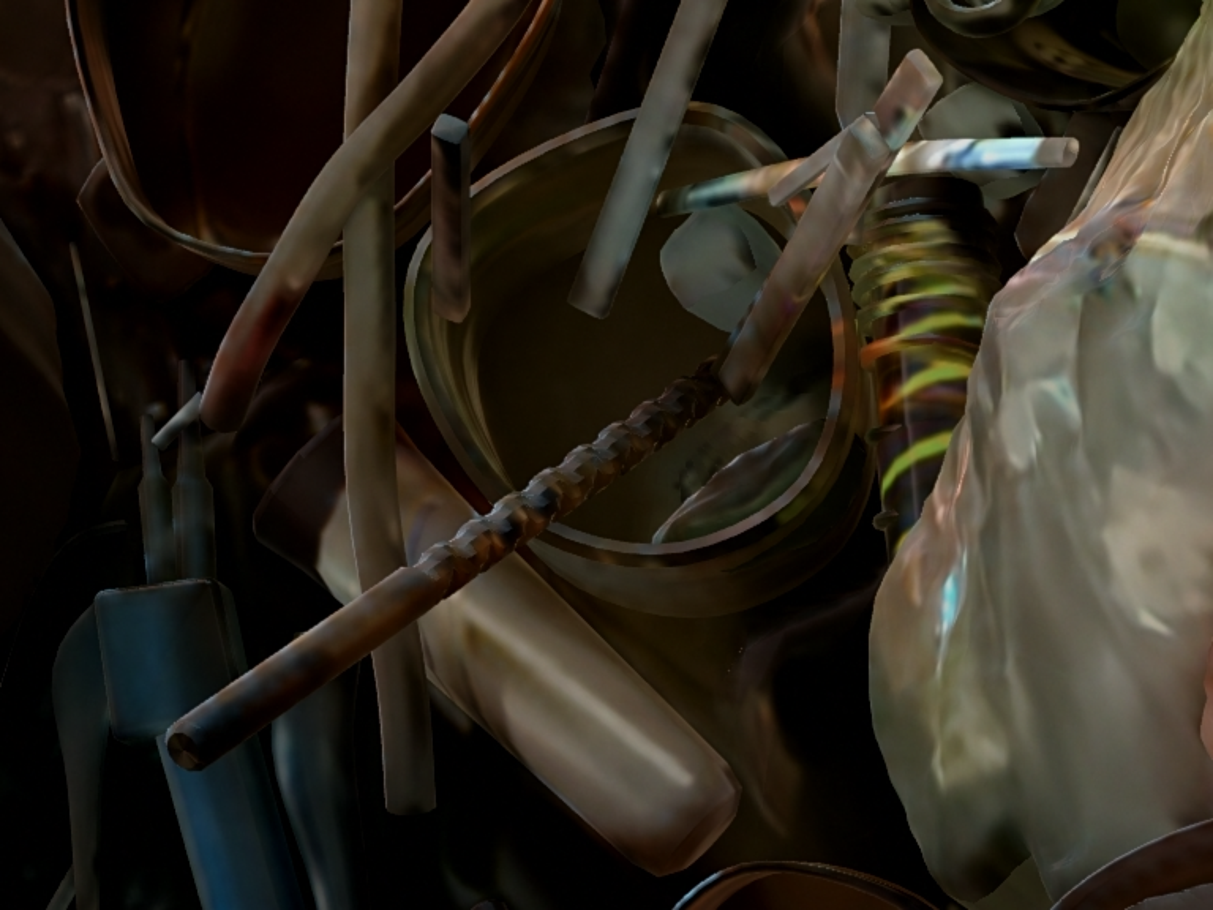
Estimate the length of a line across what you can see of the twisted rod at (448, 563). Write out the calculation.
Actual size ≈ 1.5 cm
Edges: (435, 545), (464, 585)
Size in the image = √((464 − 435)² + (585 − 545)²) = 49 px
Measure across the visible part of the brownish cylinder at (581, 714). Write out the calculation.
Actual size ≈ 4.8 cm
Edges: (527, 769), (629, 666)
Size in the image = √((629 − 527)² + (769 − 666)²) = 145 px
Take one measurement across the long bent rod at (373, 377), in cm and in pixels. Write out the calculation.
Actual size ≈ 1.6 cm
Edges: (344, 378), (394, 377)
Size in the image = √((394 − 344)² + (378 − 377)²) = 50 px
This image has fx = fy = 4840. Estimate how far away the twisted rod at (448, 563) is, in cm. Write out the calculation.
Distance from the camera = focal length × actual size / size in the image = 4840 × 1.5 / 49 = 148.2 cm
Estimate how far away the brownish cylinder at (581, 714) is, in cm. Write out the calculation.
Distance from the camera = focal length × actual size / size in the image = 4840 × 4.8 / 145 = 160.2 cm
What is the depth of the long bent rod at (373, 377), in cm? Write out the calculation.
Distance from the camera = focal length × actual size / size in the image = 4840 × 1.6 / 50 = 154.9 cm
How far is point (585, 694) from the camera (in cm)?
160.2
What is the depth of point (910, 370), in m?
1.497
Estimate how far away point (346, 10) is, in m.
1.655
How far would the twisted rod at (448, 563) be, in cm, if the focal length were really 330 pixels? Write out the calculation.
Distance from the camera = focal length × actual size / size in the image = 330 × 1.5 / 49 = 10.1 cm
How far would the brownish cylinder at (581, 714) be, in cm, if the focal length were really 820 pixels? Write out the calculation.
Distance from the camera = focal length × actual size / size in the image = 820 × 4.8 / 145 = 27.1 cm
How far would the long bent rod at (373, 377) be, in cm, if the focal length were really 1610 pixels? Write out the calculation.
Distance from the camera = focal length × actual size / size in the image = 1610 × 1.6 / 50 = 51.5 cm
